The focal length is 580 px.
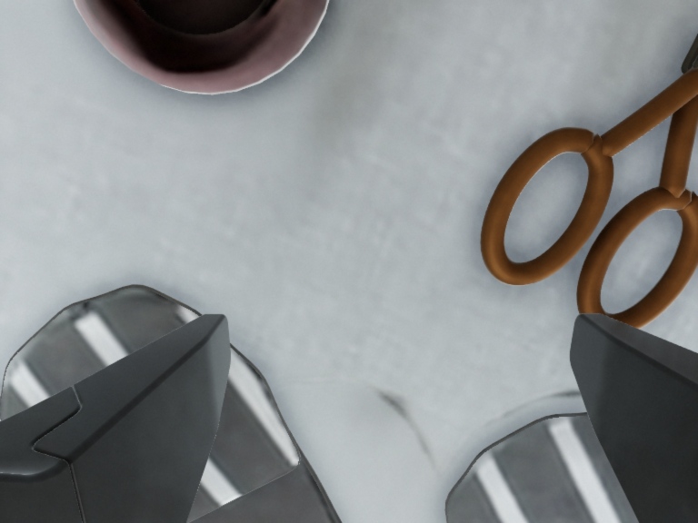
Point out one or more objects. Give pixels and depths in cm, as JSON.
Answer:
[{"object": "orange handled scissors", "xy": [506, 195], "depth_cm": 13.7}]

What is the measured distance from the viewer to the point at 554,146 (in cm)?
13.4

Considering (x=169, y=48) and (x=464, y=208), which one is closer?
(x=169, y=48)

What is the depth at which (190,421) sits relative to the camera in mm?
87

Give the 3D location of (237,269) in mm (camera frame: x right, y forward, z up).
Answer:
(-28, 144, -2)

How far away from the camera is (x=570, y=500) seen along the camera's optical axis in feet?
0.521

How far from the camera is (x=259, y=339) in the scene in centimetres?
14.9

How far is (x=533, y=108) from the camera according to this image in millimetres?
139

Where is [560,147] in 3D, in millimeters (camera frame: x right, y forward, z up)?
(49, 135, 26)

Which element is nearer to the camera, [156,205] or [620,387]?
[620,387]

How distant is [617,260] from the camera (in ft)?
0.490

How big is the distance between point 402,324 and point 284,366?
0.032 metres

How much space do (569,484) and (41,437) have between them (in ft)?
0.458

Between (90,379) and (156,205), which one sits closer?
(90,379)

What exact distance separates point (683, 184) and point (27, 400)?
0.168 metres

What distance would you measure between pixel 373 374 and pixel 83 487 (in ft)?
0.326

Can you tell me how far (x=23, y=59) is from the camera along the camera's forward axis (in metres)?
0.130

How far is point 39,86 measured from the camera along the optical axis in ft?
0.432
